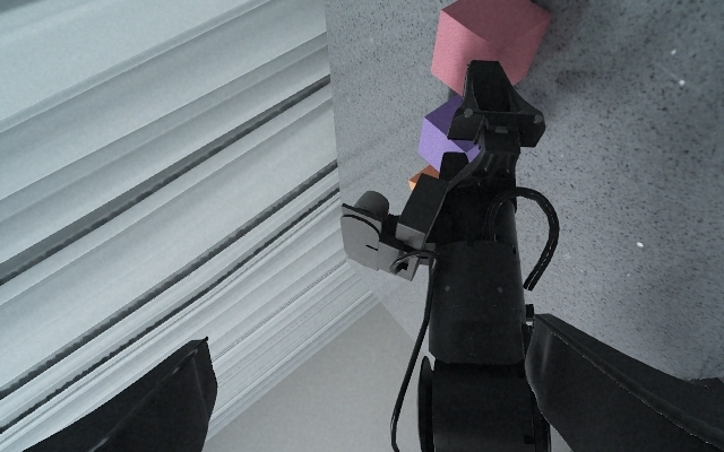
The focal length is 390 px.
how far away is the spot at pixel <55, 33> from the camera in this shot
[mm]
384 mm

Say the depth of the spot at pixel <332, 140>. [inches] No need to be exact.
34 in

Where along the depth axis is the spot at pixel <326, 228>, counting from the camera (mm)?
1208 mm

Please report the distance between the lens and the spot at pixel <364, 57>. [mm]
546 mm

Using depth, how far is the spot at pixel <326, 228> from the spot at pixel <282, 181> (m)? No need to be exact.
0.38 m

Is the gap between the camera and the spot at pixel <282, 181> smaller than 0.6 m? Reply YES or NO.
NO

